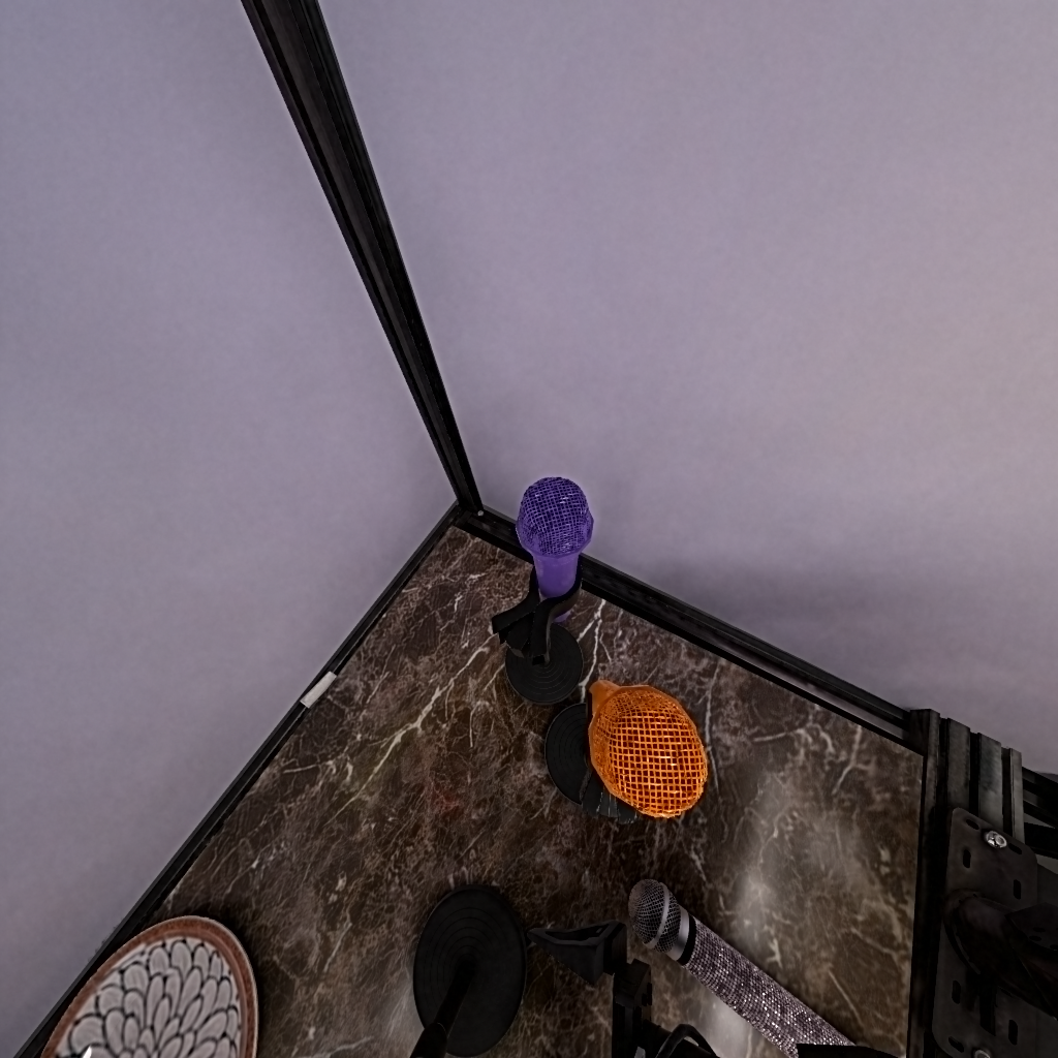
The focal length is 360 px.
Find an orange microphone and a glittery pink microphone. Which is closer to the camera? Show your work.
Orange microphone: pixel (646, 725), depth ≈ 14.3 cm
Glittery pink microphone: pixel (746, 996), depth ≈ 31.7 cm
Depths: 14.3 < 31.7
Closer to the camera: orange microphone
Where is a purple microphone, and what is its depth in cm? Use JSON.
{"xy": [539, 531], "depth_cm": 20.7}
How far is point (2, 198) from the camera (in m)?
0.177
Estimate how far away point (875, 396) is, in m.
0.224
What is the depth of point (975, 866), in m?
0.363
